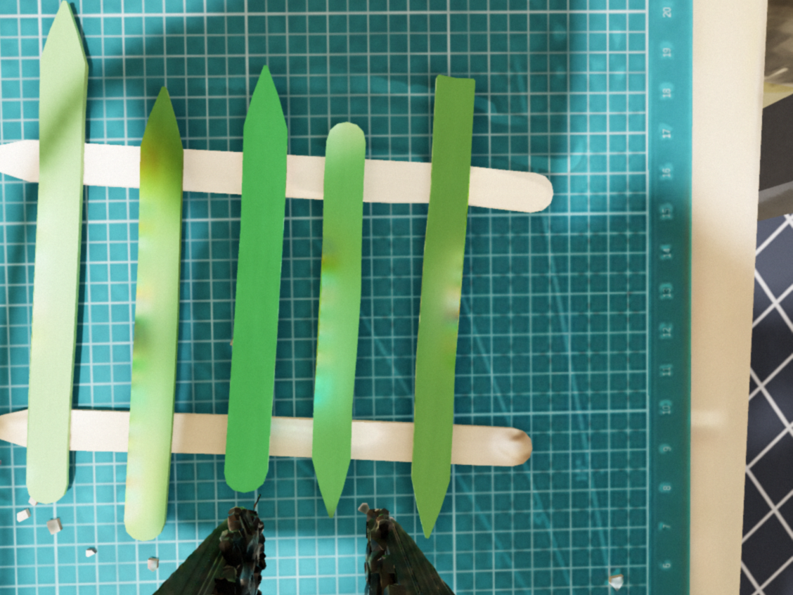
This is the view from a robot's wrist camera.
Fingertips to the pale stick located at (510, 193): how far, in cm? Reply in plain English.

The straight-line distance between the gripper tips and the pale stick located at (510, 193) is 9.9 centimetres.

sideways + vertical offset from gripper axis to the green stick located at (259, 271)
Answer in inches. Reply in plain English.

Aligning the claw with the green stick located at (259, 271) in the tool frame takes 0.6 inches to the left and 0.9 inches up.

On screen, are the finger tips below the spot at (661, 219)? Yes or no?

Yes.

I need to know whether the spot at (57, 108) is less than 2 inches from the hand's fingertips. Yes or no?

No.

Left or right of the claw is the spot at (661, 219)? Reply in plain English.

Measured against the claw, the spot at (661, 219) lies right.

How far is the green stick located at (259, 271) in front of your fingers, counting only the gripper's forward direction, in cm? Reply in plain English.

The gripper's remaining advance to be level with the green stick located at (259, 271) is 6.8 centimetres.

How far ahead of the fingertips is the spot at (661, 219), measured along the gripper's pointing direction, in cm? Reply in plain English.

Moving straight along its axis, the tool tip reaches the level of the spot at (661, 219) after 8.0 centimetres.

